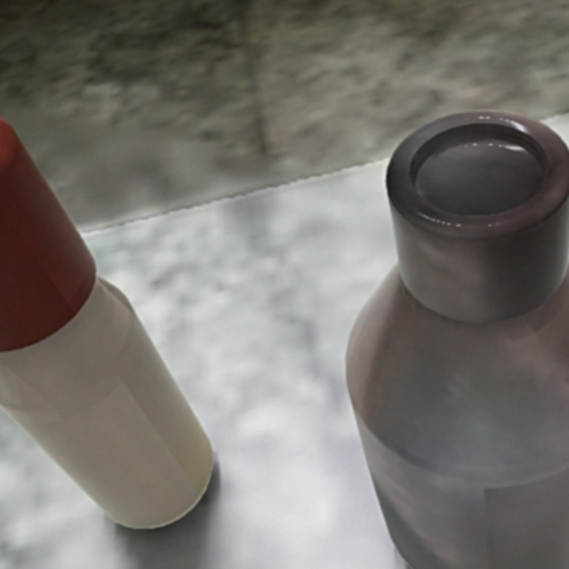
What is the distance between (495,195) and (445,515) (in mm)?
83

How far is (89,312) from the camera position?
0.656 feet

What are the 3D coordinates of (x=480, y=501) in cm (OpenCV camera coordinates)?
(4.4, 4.8, 17.3)

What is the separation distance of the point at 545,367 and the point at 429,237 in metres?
0.042

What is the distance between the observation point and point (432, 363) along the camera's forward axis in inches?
6.25

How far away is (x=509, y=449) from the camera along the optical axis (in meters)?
0.161

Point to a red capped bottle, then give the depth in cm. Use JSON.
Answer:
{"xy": [88, 410], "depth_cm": 20.7}

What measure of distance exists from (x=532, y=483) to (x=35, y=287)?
117 millimetres

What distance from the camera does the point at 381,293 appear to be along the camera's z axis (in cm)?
17.5

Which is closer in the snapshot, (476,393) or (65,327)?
(476,393)

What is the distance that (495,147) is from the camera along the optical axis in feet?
0.483

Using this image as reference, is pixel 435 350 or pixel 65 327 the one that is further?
pixel 65 327

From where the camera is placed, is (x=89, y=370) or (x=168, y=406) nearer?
(x=89, y=370)

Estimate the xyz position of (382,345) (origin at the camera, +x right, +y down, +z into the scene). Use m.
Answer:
(0.021, 0.013, 0.170)

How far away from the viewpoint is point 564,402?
15.8 cm

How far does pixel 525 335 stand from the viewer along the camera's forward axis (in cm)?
15.1

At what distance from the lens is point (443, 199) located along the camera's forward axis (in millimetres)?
141

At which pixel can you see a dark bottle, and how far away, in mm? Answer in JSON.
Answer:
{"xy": [495, 466], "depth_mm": 162}
